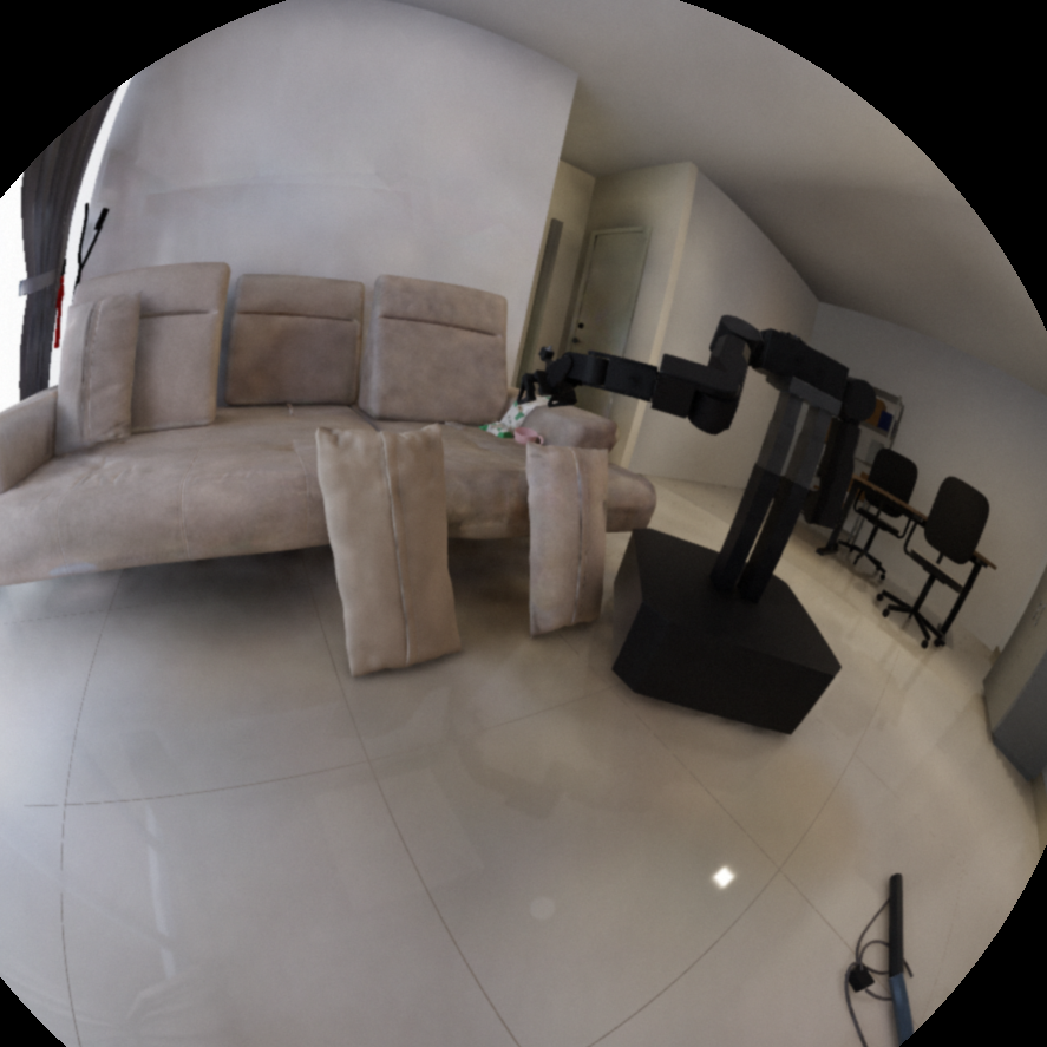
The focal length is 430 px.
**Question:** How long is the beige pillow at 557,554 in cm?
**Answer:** It measures roughly 47.4 cm.

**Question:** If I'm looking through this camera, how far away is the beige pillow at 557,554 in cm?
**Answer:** About 105.8 cm from the camera.

